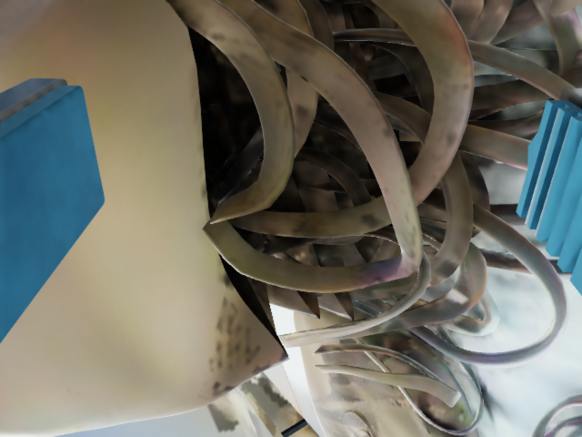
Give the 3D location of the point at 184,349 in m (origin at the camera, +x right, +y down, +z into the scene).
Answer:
(-0.071, 0.087, 0.325)

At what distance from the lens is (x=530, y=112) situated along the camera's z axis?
13.41 inches

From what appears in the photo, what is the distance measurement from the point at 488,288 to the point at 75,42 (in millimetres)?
393

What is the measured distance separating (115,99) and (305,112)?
4.28 inches

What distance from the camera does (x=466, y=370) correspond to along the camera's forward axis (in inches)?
20.92

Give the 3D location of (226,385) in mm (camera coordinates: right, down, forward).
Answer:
(-47, 122, 358)

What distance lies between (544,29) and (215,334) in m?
0.29

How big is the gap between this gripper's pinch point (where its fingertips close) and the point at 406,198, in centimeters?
15.5

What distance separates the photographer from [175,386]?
34.4 cm

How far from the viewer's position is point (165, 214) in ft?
0.87

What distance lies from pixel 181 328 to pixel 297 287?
79 mm

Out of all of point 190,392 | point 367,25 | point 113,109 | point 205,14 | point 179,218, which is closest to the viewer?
point 205,14

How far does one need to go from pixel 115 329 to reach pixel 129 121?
0.485ft

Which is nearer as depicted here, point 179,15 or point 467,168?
point 179,15

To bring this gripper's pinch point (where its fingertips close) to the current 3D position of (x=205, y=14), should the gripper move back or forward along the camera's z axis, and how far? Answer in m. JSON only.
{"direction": "forward", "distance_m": 0.135}

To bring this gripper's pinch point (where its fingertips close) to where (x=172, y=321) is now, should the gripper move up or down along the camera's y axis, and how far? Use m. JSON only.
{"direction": "down", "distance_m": 0.077}

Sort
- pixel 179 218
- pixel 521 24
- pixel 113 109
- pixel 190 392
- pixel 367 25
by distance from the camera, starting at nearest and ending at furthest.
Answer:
pixel 113 109 → pixel 179 218 → pixel 521 24 → pixel 190 392 → pixel 367 25

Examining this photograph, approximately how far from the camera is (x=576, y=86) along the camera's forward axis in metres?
0.29

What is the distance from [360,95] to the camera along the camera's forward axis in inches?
8.44

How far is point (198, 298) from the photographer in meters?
0.30

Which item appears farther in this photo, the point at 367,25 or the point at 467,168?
the point at 367,25

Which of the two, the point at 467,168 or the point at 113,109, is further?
the point at 467,168

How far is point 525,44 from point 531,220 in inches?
11.52

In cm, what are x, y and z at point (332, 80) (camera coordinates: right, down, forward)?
(1.9, -6.2, 21.9)

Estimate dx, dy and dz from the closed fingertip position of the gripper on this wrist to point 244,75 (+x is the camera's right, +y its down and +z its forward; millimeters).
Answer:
(-24, -53, 135)

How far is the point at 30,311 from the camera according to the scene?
33.2 centimetres

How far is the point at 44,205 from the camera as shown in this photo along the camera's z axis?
67 millimetres
